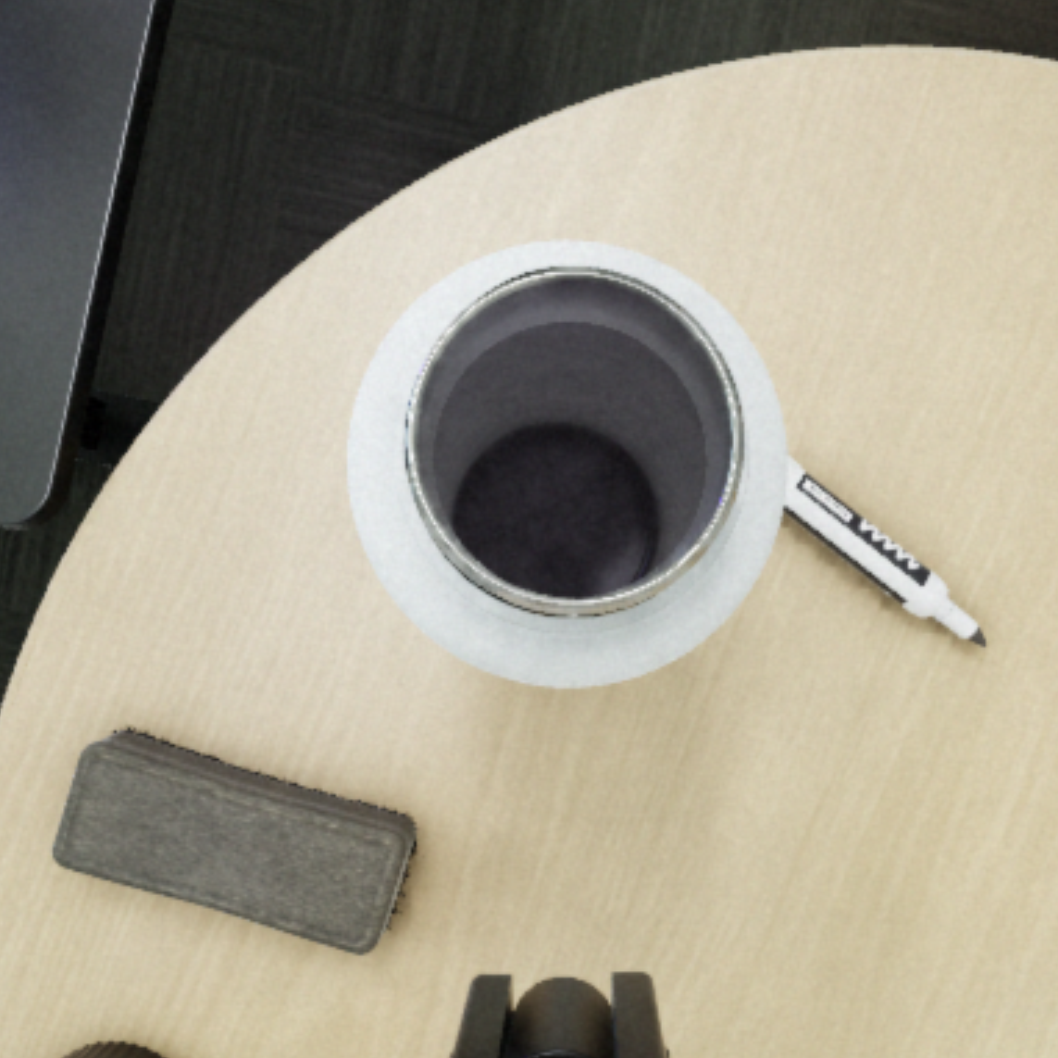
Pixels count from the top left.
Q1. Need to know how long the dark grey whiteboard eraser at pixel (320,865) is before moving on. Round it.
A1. Maybe 5 inches.

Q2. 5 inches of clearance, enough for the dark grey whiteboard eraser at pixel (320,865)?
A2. Yes

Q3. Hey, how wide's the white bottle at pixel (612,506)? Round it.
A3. It measures about 3 inches.

